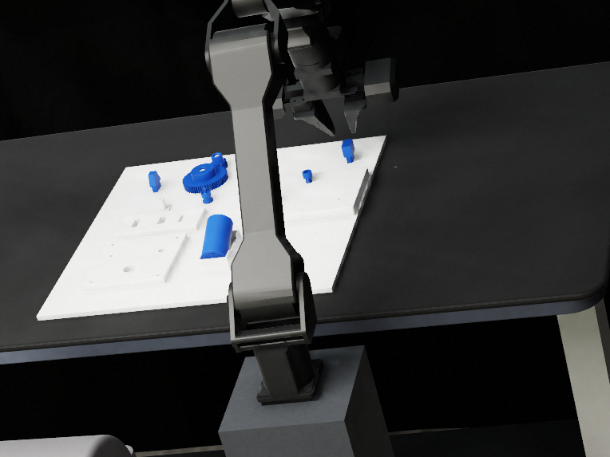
The actual distance between the thick blue cylinder at (213, 236) and the large blue gear at (213, 175) is close to 0.23 m.
The distance from the camera to the large blue gear at (213, 175) is 2.39 m.
From where the picture was taken, the thick blue cylinder at (213, 236) is about 2.18 m away.
